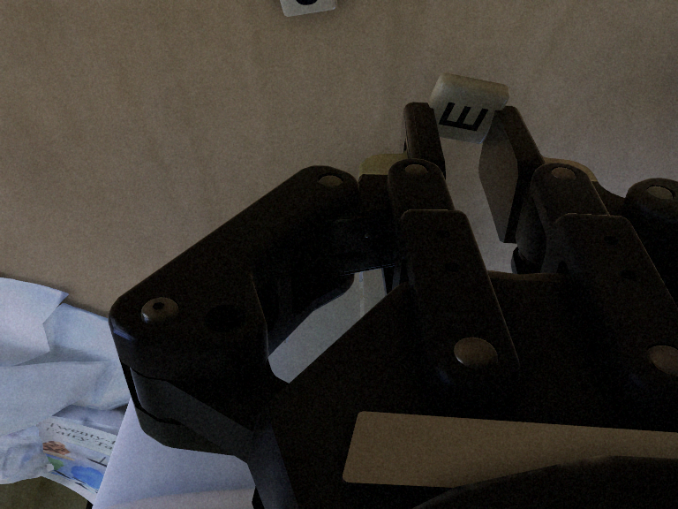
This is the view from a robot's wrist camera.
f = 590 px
1. how far is the hand from the paper towel seen at (41, 394) at the finger tips
Use cm. Just the number.
43.0
